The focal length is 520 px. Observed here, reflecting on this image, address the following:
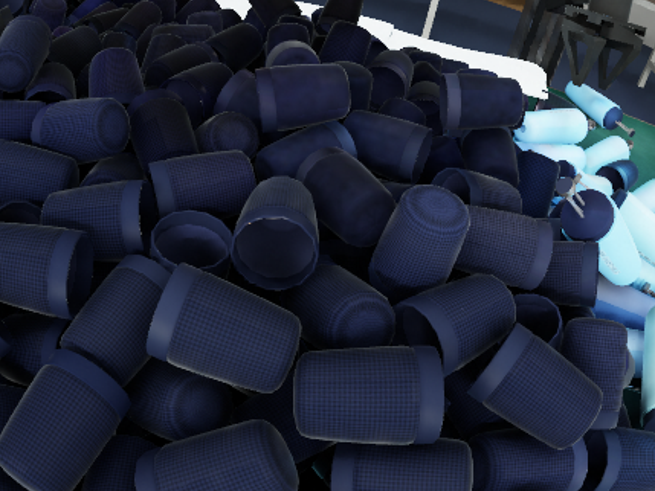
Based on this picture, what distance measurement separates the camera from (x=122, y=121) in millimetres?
246

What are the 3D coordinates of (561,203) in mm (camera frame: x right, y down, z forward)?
(169, -30, 348)

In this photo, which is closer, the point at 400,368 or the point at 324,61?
the point at 400,368

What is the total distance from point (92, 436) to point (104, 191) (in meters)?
0.10

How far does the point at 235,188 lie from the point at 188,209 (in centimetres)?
2.5

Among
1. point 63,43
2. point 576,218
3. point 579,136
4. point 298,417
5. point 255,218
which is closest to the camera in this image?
point 298,417

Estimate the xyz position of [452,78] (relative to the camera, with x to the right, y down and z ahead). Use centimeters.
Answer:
(7.4, -10.0, 29.1)

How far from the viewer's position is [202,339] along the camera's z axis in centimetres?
16.6

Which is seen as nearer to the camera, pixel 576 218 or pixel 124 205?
pixel 124 205

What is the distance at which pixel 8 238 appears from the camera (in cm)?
17.6

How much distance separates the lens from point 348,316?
0.19m

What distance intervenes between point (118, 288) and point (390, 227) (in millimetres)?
113

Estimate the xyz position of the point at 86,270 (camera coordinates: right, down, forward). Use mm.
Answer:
(-105, 12, 209)

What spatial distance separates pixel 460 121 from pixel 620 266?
137 mm

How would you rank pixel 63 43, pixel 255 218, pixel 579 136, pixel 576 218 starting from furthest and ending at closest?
pixel 579 136
pixel 63 43
pixel 576 218
pixel 255 218

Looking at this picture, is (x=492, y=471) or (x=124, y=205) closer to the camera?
(x=492, y=471)

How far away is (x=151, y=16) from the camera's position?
43.7cm

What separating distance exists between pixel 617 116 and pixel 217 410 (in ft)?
1.99

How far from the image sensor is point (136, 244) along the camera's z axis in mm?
209

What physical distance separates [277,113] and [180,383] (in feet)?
0.48

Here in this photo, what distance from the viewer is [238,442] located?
0.16 metres

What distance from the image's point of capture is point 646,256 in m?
0.34

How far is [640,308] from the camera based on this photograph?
0.32m
